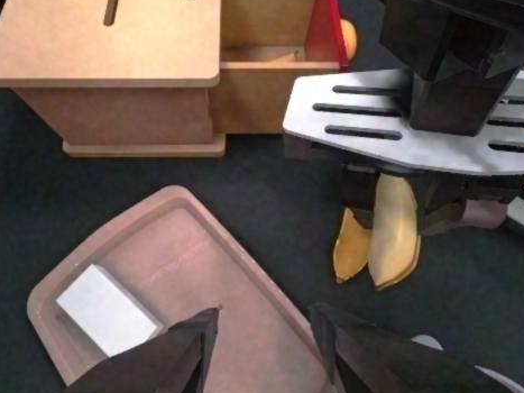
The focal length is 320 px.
I need to move sideways to line up with the wooden box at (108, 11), and the move is 4.1 inches left.
Relative to the gripper's fingertips, the toy banana is positioned 3.7 inches right, 0.4 inches up and 3.5 inches forward.
The lateral and vertical move bringing the gripper in line with the white block is 4.4 inches left and 2.3 inches down.
Measured along the approach axis, the fingertips are short of the white block by 2.8 inches.
